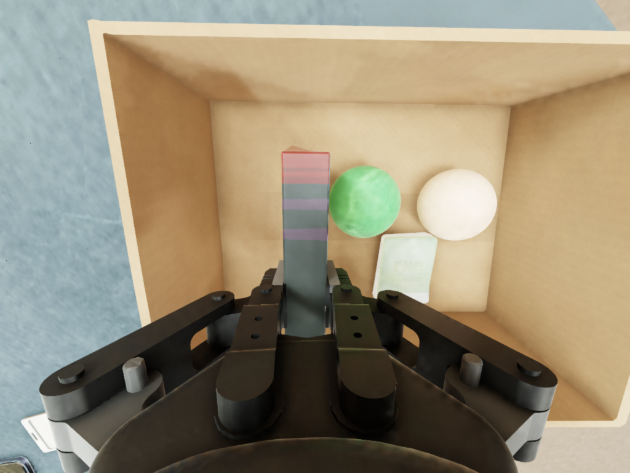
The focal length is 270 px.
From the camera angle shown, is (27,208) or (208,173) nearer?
(208,173)

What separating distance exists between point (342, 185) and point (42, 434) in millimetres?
484

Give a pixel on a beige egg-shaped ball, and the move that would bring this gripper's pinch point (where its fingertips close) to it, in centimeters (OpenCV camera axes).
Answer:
(448, 209), offset (11.2, -4.7, 6.3)

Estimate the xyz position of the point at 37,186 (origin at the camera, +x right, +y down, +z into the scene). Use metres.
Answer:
(-0.274, -0.050, 0.269)

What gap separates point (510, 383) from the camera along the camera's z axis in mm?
70

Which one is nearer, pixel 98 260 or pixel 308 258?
pixel 308 258

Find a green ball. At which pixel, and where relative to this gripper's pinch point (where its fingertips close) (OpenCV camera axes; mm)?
(360,204), offset (41, -50, 57)

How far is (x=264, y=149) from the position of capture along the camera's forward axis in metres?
0.259

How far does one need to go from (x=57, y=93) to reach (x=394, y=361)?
35.1cm

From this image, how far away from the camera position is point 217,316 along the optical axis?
0.101 meters

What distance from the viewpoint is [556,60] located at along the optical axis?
0.465 feet

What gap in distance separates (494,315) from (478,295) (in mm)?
25

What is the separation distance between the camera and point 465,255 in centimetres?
28.9

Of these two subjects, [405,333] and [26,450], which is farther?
[26,450]

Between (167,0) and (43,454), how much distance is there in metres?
0.552

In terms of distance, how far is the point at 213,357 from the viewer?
10.3cm

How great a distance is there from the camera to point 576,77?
16.8cm

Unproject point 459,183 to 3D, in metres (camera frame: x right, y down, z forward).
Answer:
(0.115, -0.042, 0.216)

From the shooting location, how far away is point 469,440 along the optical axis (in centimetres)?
5.4
